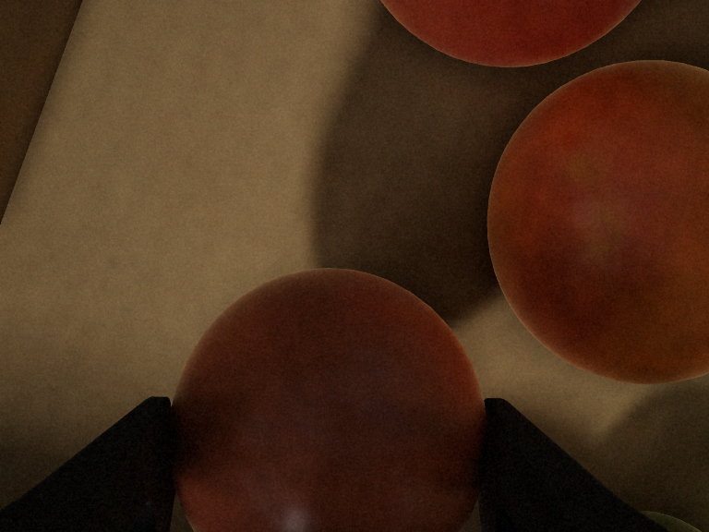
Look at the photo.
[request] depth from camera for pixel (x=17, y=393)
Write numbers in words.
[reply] six inches
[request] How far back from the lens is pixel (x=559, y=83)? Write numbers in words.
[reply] six inches
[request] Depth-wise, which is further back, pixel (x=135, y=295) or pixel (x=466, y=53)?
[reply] pixel (x=135, y=295)
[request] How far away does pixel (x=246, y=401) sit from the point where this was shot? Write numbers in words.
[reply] four inches
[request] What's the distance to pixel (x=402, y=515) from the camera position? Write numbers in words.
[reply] four inches
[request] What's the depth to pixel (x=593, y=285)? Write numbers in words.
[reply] four inches
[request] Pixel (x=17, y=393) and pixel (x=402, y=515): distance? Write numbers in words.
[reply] four inches
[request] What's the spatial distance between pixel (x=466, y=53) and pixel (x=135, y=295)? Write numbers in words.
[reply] three inches
